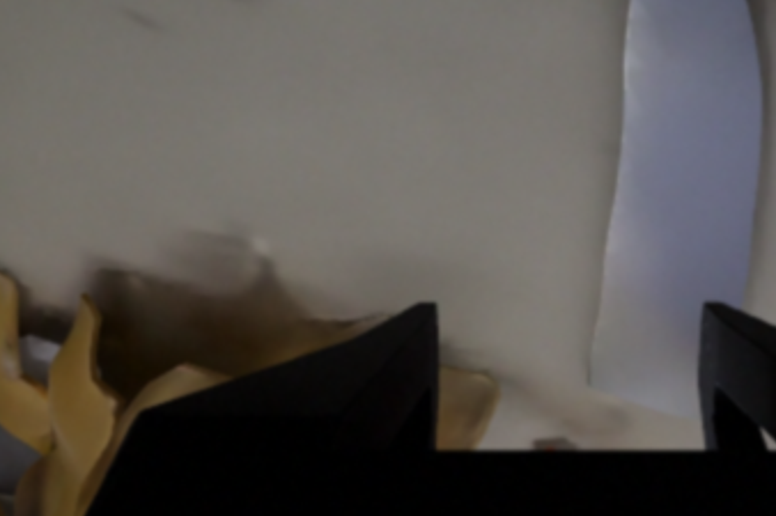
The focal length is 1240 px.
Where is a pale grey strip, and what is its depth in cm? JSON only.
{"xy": [662, 198], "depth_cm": 22.1}
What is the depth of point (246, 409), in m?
0.112
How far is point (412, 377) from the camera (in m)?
0.153
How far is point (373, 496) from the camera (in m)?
0.101
